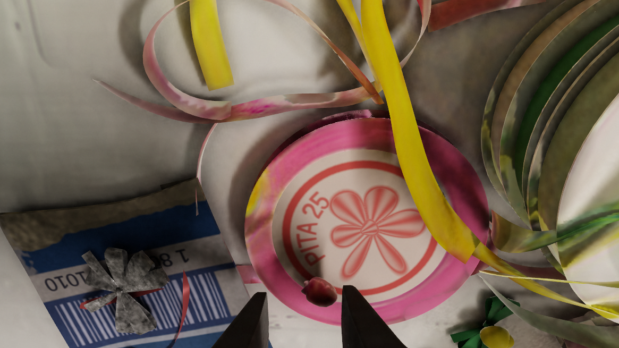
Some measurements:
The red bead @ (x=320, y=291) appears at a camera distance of 0.113 m.
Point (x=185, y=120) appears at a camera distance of 0.101 m.
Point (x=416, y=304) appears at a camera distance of 0.125 m.
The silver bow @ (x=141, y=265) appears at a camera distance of 0.116 m.
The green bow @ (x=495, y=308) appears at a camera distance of 0.132 m.
